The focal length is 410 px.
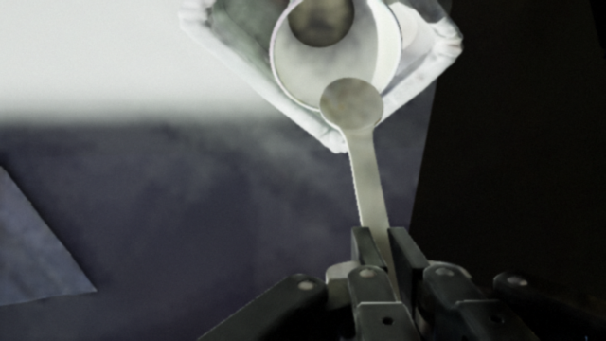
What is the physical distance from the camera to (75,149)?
46.4 cm

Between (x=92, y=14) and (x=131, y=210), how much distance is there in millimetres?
235

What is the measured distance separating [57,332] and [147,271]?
8.09 inches

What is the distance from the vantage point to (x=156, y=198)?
0.507m

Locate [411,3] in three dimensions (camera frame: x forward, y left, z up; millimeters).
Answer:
(314, -82, 127)

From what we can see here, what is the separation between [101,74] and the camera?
1.372 ft

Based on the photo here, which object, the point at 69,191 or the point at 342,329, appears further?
the point at 69,191

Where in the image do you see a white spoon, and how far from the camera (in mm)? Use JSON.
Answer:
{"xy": [364, 109], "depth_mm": 236}

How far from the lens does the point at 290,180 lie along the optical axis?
503 millimetres

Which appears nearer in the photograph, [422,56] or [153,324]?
[422,56]

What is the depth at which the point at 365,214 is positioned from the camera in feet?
0.555

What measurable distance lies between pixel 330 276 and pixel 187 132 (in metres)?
0.364

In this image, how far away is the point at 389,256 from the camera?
15.6cm

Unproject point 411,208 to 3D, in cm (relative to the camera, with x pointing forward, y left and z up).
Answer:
(53.7, -14.1, -5.0)

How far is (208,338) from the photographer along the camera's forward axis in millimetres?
93

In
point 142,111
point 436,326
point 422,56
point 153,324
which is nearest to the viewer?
point 436,326

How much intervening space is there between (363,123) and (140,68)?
0.285m

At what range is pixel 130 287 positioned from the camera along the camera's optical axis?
0.592 meters
